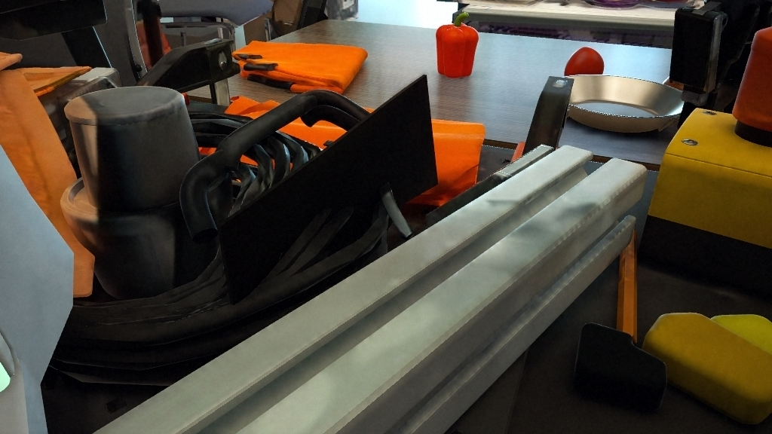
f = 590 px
true width of the red bell pepper at 454,40:
5 centimeters
the red bell pepper at 454,40 real-world length:
7 centimeters
estimated depth of the red bell pepper at 454,40:
67 centimeters
point-to-point distance the red bell pepper at 454,40–the orange cloth at 320,71:
16 centimeters
